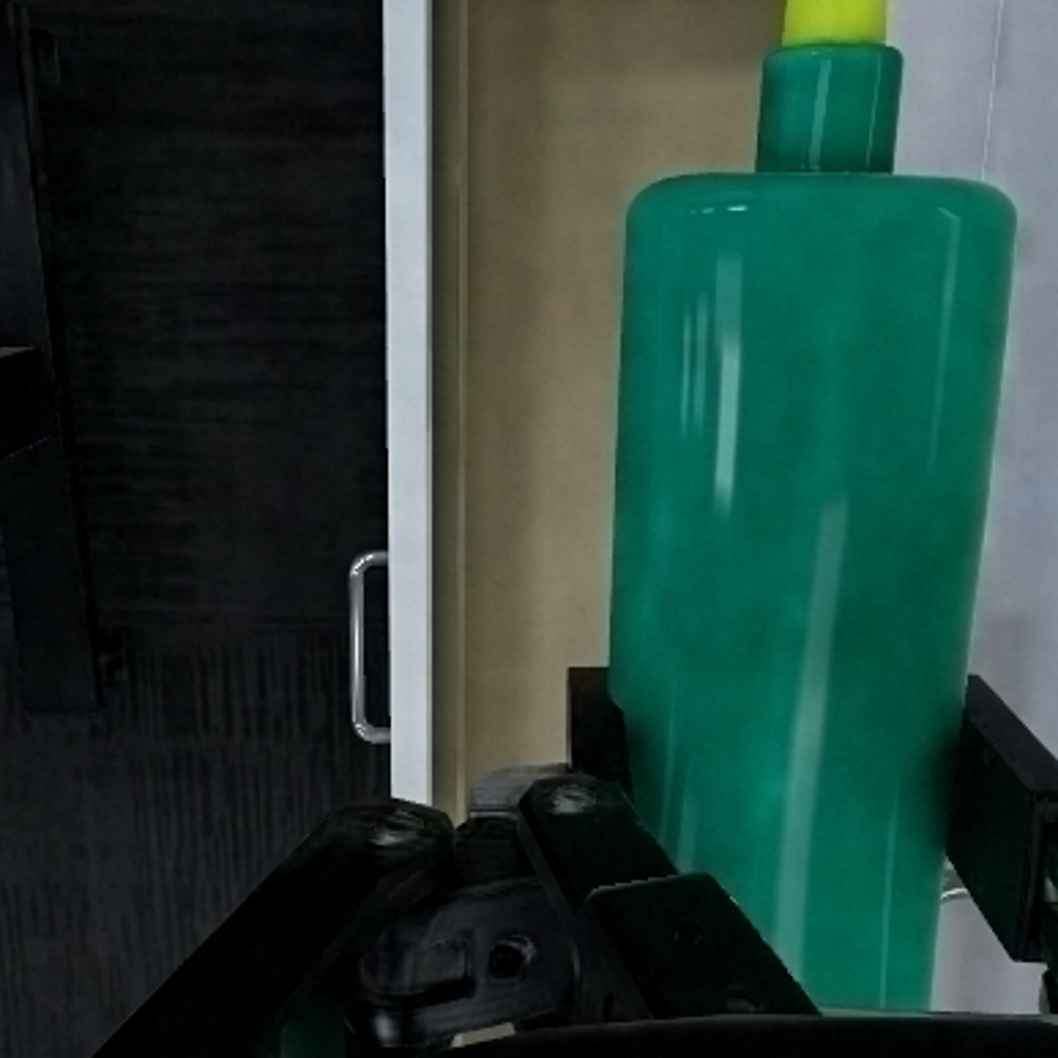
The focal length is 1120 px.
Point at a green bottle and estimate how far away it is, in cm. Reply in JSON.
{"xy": [848, 332], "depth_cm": 12.3}
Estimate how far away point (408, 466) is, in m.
0.497
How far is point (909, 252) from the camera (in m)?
0.122
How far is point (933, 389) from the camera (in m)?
0.126
